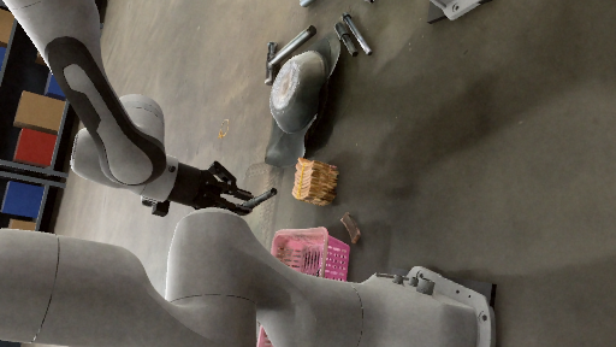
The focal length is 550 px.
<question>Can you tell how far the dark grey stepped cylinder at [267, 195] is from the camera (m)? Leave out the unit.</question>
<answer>1.05</answer>
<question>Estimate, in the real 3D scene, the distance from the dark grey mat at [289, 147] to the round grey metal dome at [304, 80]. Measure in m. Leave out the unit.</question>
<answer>0.17</answer>
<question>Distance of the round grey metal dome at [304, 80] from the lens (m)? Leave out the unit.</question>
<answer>1.22</answer>
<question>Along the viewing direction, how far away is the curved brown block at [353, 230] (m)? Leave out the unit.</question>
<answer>1.01</answer>
